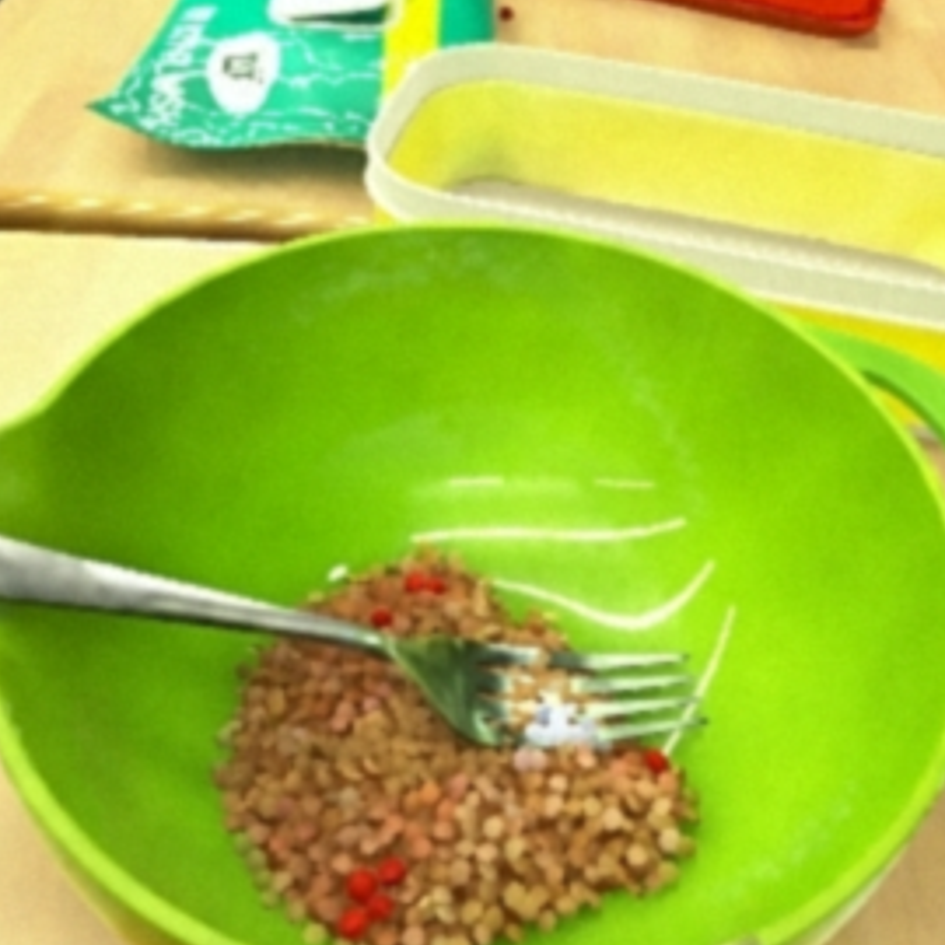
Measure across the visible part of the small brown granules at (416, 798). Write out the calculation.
Actual span ≈ 8.5 cm
Edges: (287, 905), (576, 668)
Span in the image = √((576 − 287)² + (905 − 668)²) = 374 px
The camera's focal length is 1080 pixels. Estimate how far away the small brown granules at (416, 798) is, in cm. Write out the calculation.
Depth = focal length × actual span ÷ span in the image = 1080 × 8.5 ÷ 374 = 24.5 cm
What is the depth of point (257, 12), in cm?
46.5
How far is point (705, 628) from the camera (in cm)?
27.7
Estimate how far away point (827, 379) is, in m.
0.255
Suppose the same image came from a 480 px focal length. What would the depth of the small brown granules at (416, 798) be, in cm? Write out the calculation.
Depth = focal length × actual span ÷ span in the image = 480 × 8.5 ÷ 374 = 10.9 cm
